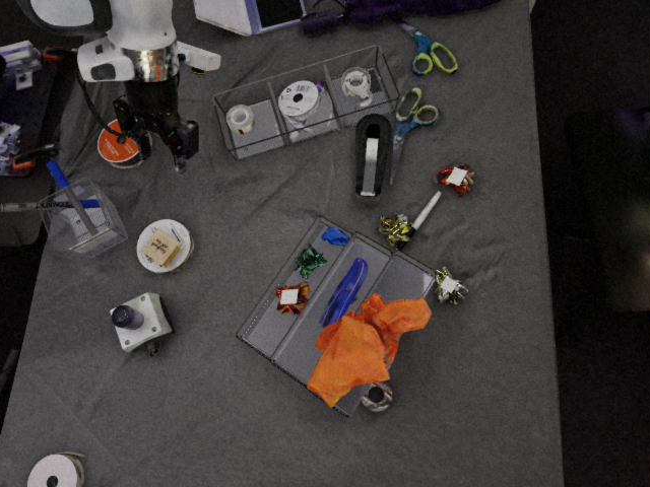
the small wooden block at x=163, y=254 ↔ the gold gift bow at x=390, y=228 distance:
400 mm.
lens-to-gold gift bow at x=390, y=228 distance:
849 mm.
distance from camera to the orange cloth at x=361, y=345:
694 mm.
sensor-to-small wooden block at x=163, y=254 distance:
850 mm.
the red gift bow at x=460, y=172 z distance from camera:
862 mm.
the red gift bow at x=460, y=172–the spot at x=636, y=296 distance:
527 mm.
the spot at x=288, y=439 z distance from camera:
783 mm.
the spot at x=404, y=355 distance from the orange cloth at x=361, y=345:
146 mm.
